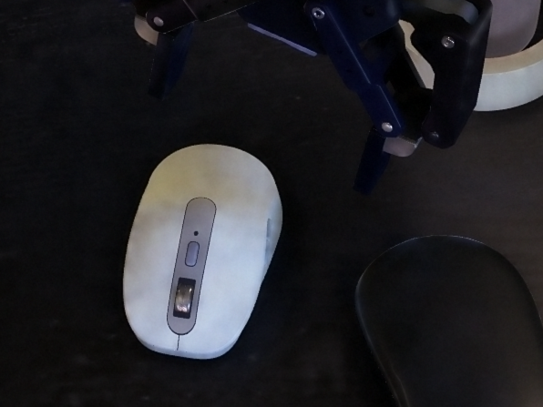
Question: Depth check: which is nearer the camera, the point at (312, 34) or the beige tape roll at (517, 89)?
Answer: the point at (312, 34)

Question: How far back from the lens is the white mouse at (173, 283) in millimetres?
Answer: ~1081 mm

Question: How much distance separates the camera from the point at (242, 286) in millimetres?
Answer: ~1082 mm

Question: Give me the direct distance from the white mouse at (173, 283) to the beige tape roll at (517, 89). In millimetres, please.
Answer: ~185 mm

Question: the point at (227, 152) further than 650 mm from cam
Answer: yes

